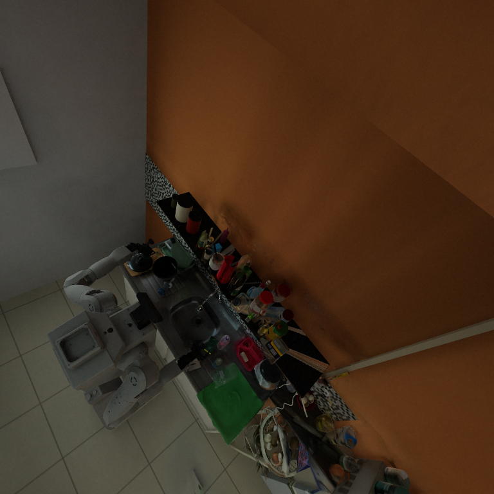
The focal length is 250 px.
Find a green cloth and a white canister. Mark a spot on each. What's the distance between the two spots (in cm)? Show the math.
Green cloth: pixel (230, 401), depth: about 177.5 cm
White canister: pixel (185, 199), depth: about 161.1 cm
Difference in the image plane: about 144.0 cm
Depth difference = 177.5 - 161.1 = 16.4 cm
Total distance = sqrt(difference in the image plane^2 + depth difference^2) = sqrt(144.0^2 + 16.4^2) = 144.9 cm
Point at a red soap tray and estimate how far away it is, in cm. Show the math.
Pixel: (247, 347)
Edge pixels: (240, 342), (256, 364)
Size in pixels = sqrt((256 - 240)^2 + (364 - 342)^2) = 27 px
Real size: about 21.0 cm
Distance = focal length * real size / size in pixels = 250 * 21.0 / 27 = 194.4 cm
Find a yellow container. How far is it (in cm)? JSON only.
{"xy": [272, 329], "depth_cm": 134.8}
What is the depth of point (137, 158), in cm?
216.6
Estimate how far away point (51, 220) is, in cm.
209.6
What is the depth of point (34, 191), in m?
1.816
